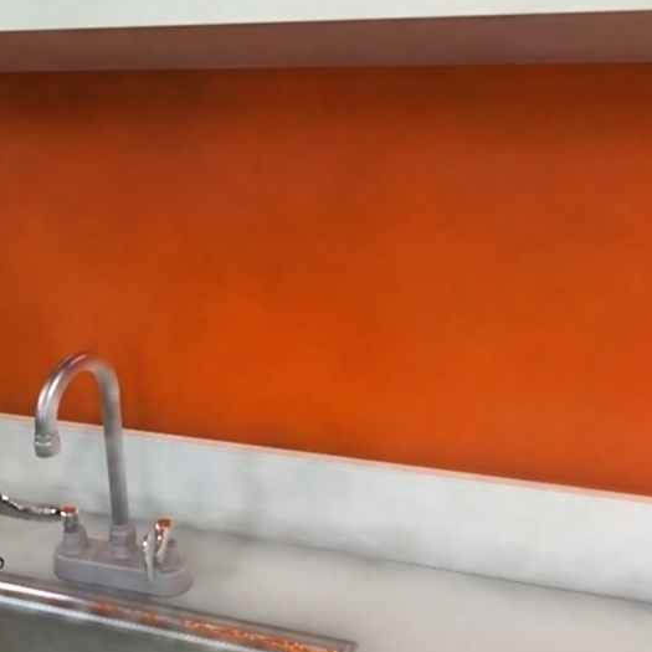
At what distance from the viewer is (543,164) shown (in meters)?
0.58

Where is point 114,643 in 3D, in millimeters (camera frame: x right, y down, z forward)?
(-195, 293, 600)

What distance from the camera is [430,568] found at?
2.259ft

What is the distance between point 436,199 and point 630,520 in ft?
1.12

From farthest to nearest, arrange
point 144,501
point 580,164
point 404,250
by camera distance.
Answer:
point 144,501 > point 404,250 > point 580,164

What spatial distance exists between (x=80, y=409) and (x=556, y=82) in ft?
1.88

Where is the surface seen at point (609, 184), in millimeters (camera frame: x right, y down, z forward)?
(228, -114, 575)

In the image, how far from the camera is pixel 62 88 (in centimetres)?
64.6

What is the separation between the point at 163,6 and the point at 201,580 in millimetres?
506

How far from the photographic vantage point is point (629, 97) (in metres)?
0.56

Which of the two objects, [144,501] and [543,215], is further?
[144,501]

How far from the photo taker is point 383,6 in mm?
389

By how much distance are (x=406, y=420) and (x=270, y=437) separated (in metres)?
0.14

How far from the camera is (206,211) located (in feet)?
2.13

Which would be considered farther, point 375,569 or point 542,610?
point 375,569

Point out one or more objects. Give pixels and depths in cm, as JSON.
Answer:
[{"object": "faucet spout", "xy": [109, 399], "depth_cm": 60.1}, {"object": "faucet handle", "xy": [71, 512], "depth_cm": 63.9}]

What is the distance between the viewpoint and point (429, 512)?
0.67 metres

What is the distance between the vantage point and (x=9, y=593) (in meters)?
0.62
